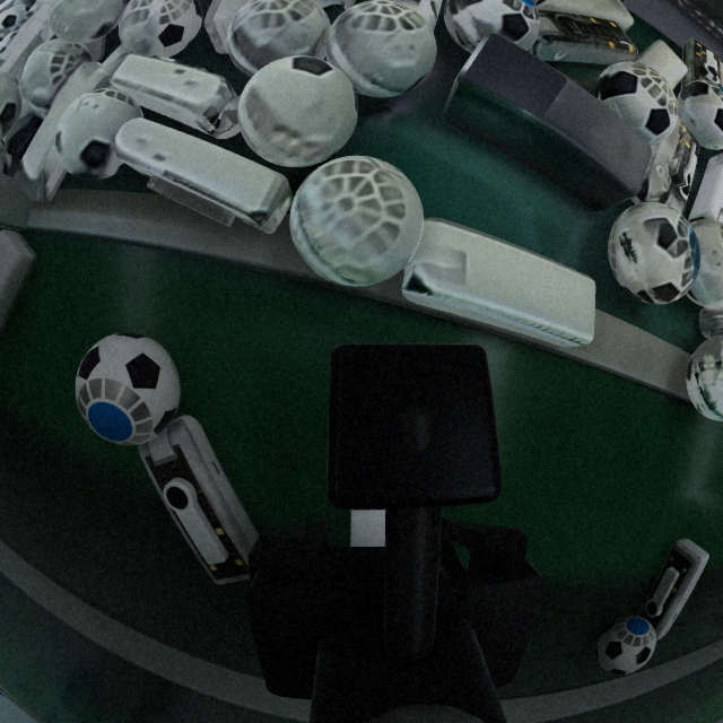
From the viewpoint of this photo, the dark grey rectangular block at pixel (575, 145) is 14.0 centimetres away.
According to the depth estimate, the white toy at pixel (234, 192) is 15.0 centimetres from the camera.
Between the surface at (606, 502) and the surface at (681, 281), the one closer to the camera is the surface at (681, 281).
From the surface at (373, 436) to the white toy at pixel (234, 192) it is 13.6 centimetres.
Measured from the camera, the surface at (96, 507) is 21.7 centimetres away.
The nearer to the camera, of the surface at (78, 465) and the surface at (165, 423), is the surface at (165, 423).
